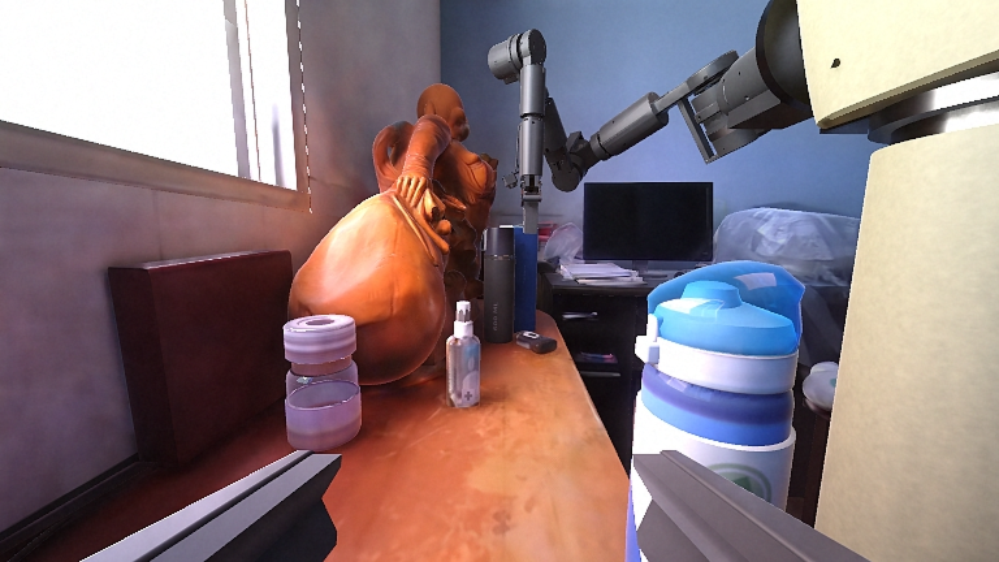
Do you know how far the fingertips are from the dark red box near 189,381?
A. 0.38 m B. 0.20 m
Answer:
A. 0.38 m
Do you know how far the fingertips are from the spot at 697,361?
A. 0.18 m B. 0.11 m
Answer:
B. 0.11 m
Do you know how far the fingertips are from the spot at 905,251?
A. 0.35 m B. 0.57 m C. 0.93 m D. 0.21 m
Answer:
A. 0.35 m
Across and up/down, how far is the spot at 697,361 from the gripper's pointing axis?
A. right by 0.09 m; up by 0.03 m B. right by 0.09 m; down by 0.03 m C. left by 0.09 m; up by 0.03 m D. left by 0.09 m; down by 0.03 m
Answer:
A. right by 0.09 m; up by 0.03 m
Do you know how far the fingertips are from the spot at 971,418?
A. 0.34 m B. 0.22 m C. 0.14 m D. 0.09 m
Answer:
A. 0.34 m
